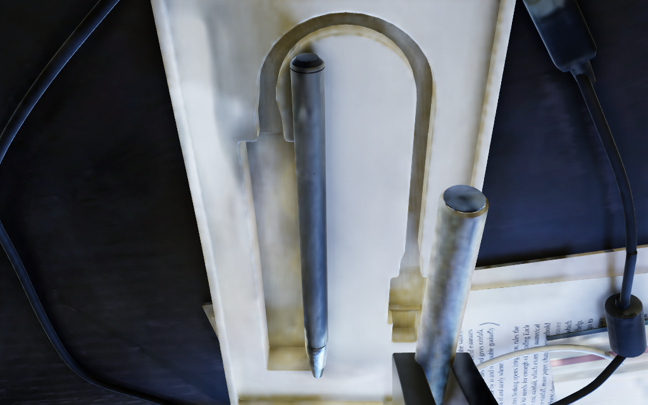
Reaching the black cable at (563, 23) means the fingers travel 0.04 m right, 0.10 m up and 0.01 m forward.
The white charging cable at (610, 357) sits 0.12 m from the gripper's fingertips.
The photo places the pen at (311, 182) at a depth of 0.17 m.
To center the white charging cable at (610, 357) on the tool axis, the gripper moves 0.09 m right and 0.03 m down.
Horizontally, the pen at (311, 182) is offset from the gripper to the left.
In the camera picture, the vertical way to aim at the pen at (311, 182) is up.
